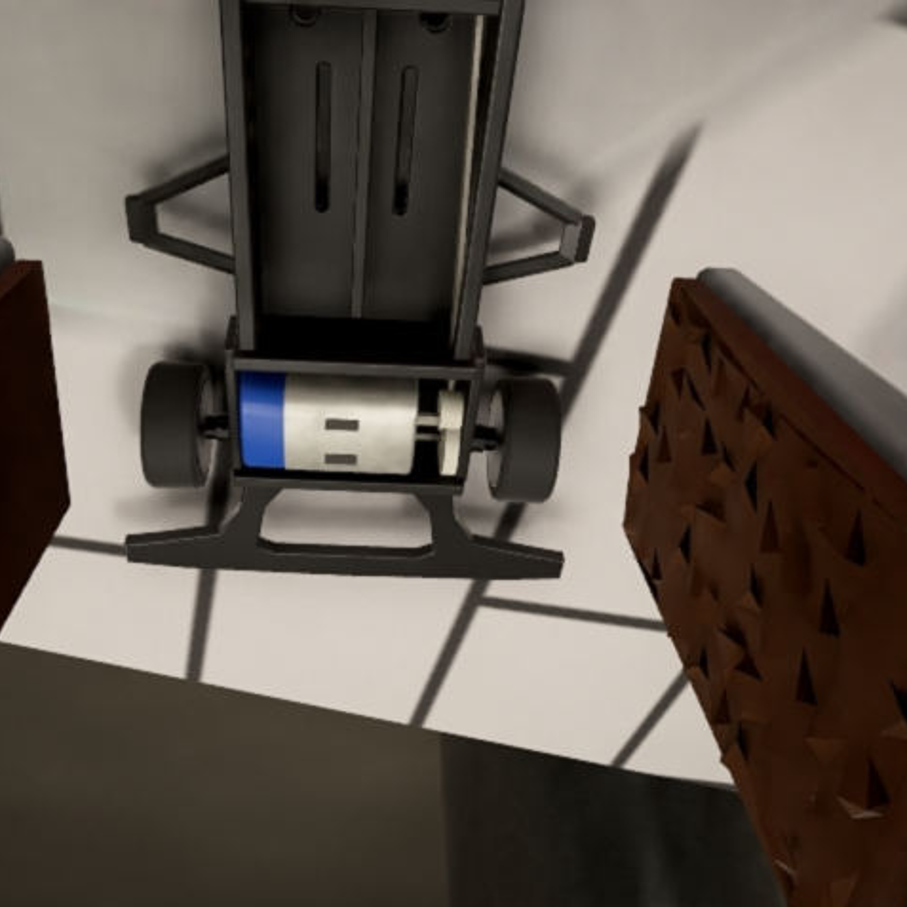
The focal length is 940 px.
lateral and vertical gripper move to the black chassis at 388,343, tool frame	0.5 centimeters right / 1.5 centimeters down
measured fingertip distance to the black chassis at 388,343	5.5 centimeters
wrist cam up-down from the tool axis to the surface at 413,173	1.0 centimeters up
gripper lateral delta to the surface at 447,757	4.3 centimeters right
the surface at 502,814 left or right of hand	right
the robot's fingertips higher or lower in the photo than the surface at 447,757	higher
